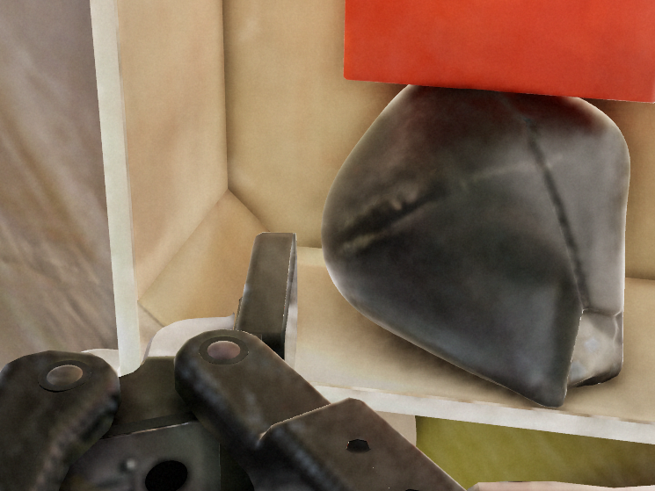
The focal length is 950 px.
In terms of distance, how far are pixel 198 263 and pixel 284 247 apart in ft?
0.174

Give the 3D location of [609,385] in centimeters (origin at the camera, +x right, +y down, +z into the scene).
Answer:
(5.3, 2.6, 17.9)

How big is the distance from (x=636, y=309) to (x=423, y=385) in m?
0.058

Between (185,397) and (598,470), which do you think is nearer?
(185,397)

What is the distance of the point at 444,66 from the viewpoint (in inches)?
7.04

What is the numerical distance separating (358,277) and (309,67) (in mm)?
61

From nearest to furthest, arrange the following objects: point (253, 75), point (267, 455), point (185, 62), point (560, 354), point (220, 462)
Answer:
point (267, 455)
point (220, 462)
point (560, 354)
point (185, 62)
point (253, 75)

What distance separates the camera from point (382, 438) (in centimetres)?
9.5

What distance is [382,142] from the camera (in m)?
0.182

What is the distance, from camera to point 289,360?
147 millimetres

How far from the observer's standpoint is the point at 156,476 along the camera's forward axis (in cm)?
11.7

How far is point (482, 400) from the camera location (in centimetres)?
17.4

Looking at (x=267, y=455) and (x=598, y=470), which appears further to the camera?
(x=598, y=470)

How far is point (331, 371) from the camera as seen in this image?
0.182 m

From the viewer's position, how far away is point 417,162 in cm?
16.9

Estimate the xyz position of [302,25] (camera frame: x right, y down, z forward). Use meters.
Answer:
(-0.006, -0.049, 0.211)
